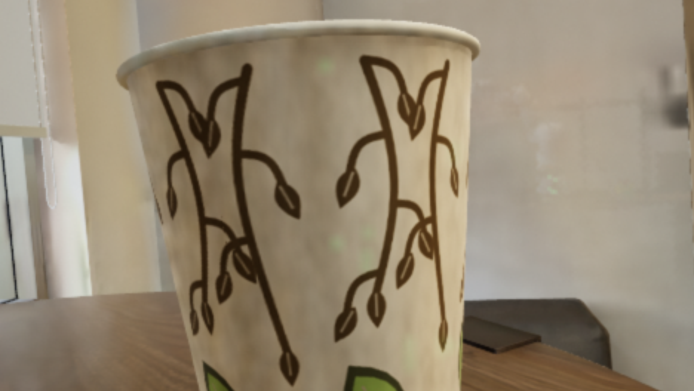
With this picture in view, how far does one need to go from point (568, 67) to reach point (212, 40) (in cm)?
153.2

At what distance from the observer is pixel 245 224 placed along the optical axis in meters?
0.109

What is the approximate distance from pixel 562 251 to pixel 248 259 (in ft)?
5.008

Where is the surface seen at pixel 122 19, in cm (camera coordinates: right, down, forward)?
(-64.2, -50.3, 162.4)

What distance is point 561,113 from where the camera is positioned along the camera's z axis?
4.875ft

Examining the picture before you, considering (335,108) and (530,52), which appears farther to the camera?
(530,52)

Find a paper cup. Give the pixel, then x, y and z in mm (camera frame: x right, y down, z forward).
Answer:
[282,203], at (-12, 2, 107)

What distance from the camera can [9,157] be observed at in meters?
1.396

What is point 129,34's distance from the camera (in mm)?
1657

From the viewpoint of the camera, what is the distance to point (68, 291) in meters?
1.434

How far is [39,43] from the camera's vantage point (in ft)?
4.601

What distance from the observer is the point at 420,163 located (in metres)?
0.113

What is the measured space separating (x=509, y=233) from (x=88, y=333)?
1324mm

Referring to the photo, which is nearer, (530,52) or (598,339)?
(598,339)

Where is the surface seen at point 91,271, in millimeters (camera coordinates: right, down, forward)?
(-638, 191, 1426)

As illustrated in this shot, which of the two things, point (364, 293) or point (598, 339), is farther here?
point (598, 339)

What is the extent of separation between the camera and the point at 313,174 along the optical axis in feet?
0.347
